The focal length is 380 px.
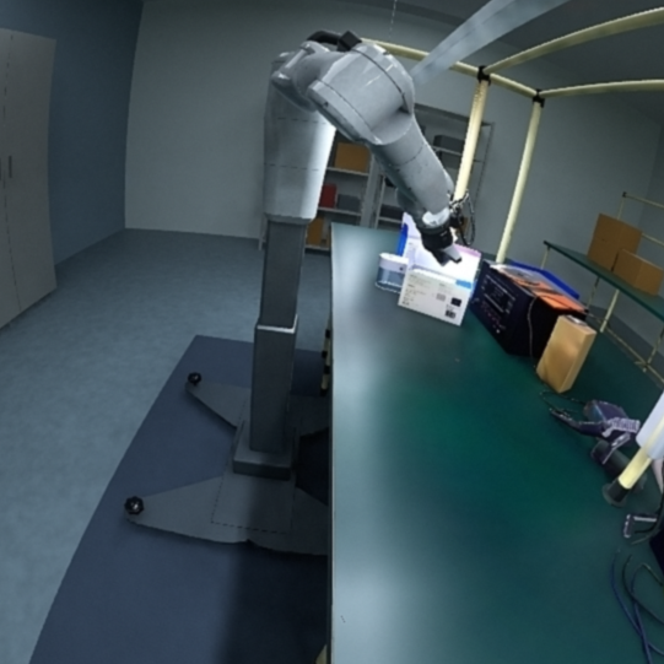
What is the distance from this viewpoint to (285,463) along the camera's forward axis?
1.239m

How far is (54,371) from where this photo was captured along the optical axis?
1597 millimetres

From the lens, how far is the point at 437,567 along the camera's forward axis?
33.9cm

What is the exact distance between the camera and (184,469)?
127.1 centimetres

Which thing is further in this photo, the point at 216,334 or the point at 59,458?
the point at 216,334

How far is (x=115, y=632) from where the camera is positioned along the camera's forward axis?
2.212 feet

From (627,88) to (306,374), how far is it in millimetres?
1852

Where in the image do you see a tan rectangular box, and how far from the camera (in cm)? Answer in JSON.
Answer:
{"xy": [566, 356], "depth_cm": 68.7}

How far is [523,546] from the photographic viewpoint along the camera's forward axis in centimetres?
36.7

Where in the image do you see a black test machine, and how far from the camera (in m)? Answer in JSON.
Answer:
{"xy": [512, 318], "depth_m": 0.820}

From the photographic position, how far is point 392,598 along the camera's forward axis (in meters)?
0.302

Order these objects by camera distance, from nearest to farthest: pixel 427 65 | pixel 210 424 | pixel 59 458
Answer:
pixel 427 65, pixel 59 458, pixel 210 424

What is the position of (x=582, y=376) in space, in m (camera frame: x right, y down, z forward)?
(0.628, 0.102, 0.802)

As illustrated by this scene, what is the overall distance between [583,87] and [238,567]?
6.182 feet

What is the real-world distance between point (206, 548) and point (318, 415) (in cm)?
76.5

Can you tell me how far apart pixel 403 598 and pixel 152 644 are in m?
0.873

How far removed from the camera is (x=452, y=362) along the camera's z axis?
0.749 m

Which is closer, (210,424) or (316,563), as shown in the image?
(316,563)

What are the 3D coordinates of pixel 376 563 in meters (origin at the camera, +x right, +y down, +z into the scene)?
(0.047, 0.238, 0.338)
